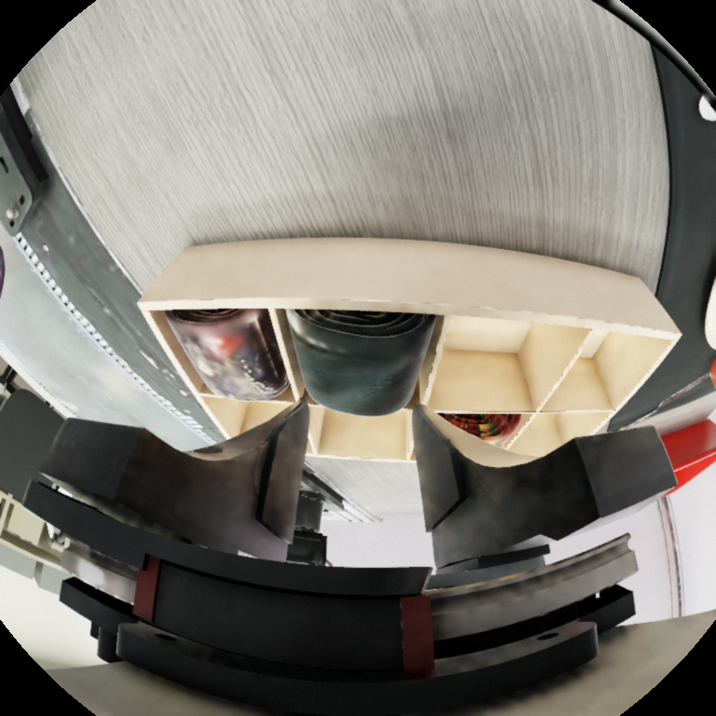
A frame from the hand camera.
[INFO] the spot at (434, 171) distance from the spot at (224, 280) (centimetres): 11
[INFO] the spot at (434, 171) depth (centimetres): 12
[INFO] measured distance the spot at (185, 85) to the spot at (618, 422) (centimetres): 50
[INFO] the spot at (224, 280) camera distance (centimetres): 13
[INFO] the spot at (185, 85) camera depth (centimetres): 9
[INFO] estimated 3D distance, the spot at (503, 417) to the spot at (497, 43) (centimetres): 21
